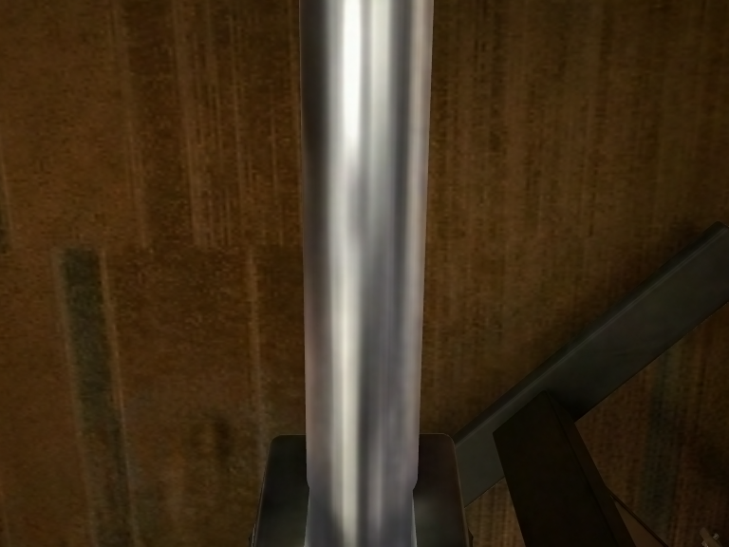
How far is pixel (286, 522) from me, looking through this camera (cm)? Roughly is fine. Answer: 11cm, roughly.
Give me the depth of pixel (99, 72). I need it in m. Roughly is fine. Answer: About 0.90m from the camera.
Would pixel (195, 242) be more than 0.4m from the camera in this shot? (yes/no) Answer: yes
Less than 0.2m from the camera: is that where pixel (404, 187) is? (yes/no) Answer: yes
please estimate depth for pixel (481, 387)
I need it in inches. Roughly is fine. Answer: I'd estimate 40in.
